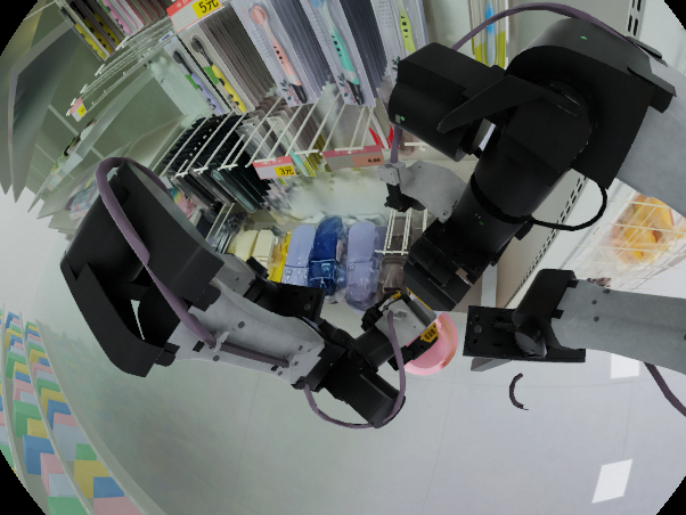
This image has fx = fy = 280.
Not the pixel distance, the real one: how far is the black toothbrush packet at (236, 187) from the lavender slippers at (366, 279), in cm? Answer in a sentence.
Answer: distance from the black toothbrush packet at (236, 187) to the lavender slippers at (366, 279) is roughly 50.1 cm
So which is further, the lavender toothbrush packet at (212, 96) or the black toothbrush packet at (236, 187)? Answer in a sentence.
Answer: Between the lavender toothbrush packet at (212, 96) and the black toothbrush packet at (236, 187), the one lying at greater depth is the black toothbrush packet.
How far is the coral pink toothbrush packet at (268, 30) from me, looking through this camera, in cm? Answer in a sentence.
Answer: Looking through the camera, the coral pink toothbrush packet at (268, 30) is about 27.2 cm away.
Give the depth of the red price label at (185, 11) relative to the camera. Answer in cm. Answer in a sentence.
Answer: The distance between the lens and the red price label at (185, 11) is 17.3 cm.
Where along the depth axis is pixel (470, 271), counting from the camera, in cm? Answer in a sentence.
Answer: Pixel (470, 271) lies at roughly 20.6 cm from the camera.
